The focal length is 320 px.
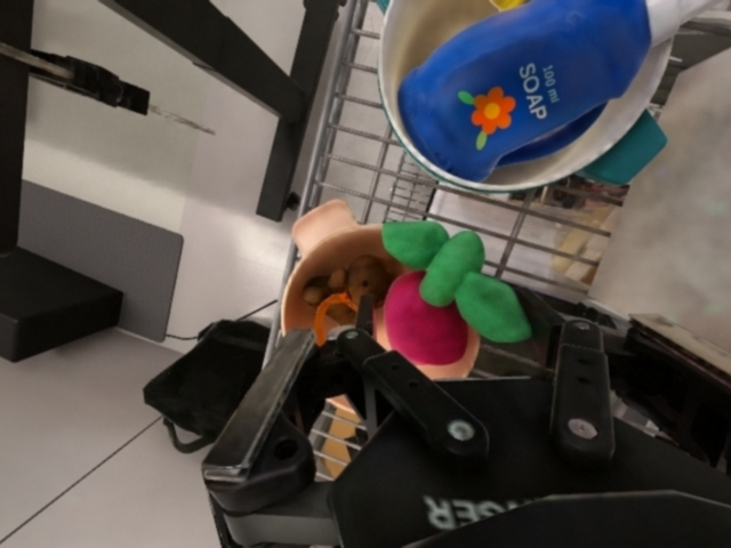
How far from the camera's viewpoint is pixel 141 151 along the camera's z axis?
1055 mm

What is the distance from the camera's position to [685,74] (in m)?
0.178

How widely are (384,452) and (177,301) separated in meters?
1.258

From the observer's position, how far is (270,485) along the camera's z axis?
6.9cm

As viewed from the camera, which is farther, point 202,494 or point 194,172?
point 194,172

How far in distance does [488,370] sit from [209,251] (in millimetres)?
925

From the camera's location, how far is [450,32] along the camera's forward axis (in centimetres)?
19.9

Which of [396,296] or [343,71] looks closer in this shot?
[396,296]

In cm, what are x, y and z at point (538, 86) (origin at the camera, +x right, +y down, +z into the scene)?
(7.5, -8.1, 13.9)

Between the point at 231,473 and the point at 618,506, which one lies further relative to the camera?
the point at 231,473

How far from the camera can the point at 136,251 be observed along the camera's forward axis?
44.15 inches

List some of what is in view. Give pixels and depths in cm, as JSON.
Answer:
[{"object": "magenta toy", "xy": [440, 320], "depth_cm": 17.6}]

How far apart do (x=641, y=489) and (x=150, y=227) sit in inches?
51.64

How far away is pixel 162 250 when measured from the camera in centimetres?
110.2

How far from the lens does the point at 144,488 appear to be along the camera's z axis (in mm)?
688

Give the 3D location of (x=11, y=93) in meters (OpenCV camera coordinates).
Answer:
(-0.258, -0.132, 0.234)

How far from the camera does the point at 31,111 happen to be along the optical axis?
3.600ft

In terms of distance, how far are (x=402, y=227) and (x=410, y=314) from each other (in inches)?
1.93
